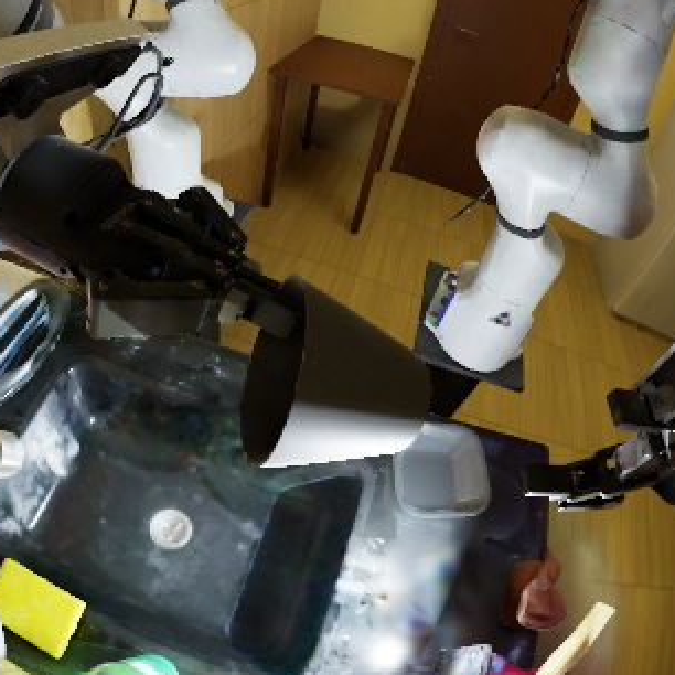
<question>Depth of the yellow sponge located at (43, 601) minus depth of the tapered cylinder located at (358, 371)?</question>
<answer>approx. 17.1 centimetres</answer>
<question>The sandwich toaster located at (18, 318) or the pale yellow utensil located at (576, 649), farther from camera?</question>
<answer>the sandwich toaster</answer>
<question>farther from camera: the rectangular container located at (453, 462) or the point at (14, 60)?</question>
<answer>the rectangular container located at (453, 462)</answer>
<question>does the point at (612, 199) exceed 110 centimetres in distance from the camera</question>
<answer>no</answer>
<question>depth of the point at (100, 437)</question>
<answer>approx. 61.8 centimetres</answer>
